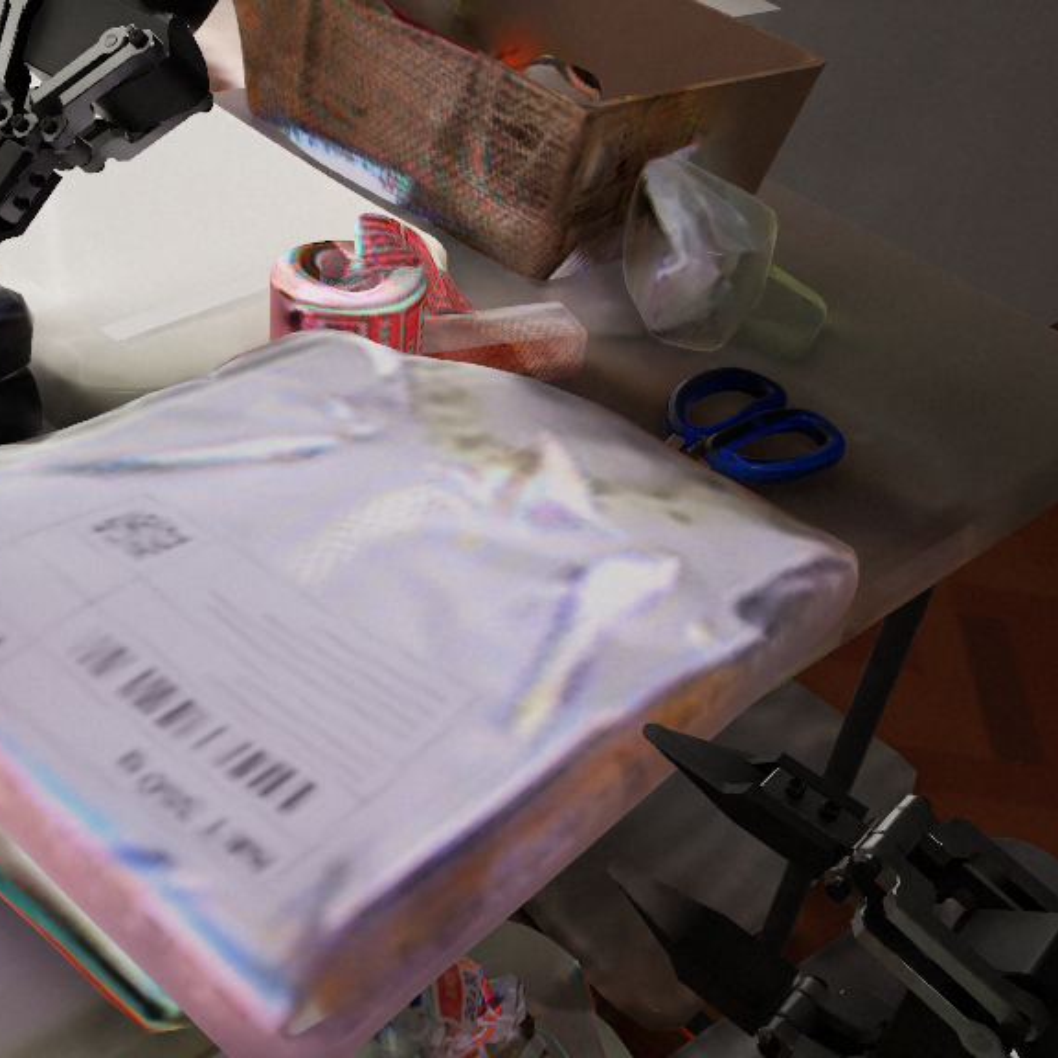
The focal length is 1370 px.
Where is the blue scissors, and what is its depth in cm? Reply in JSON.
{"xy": [779, 471], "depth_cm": 66.4}
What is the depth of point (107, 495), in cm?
43.2
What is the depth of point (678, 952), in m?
0.39
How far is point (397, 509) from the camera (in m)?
0.45
